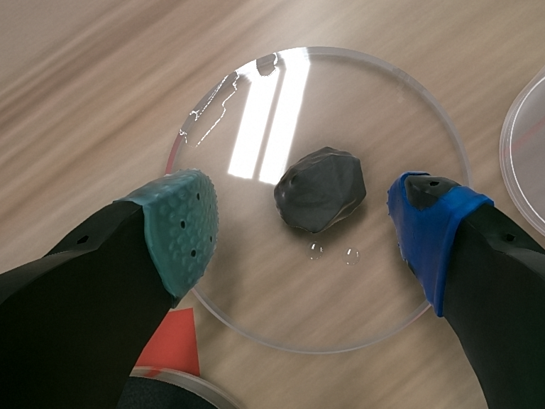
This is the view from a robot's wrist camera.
Input: Distance-wise, which is closer to the fingertips: point (98, 104) or point (12, 150)?
Output: point (98, 104)
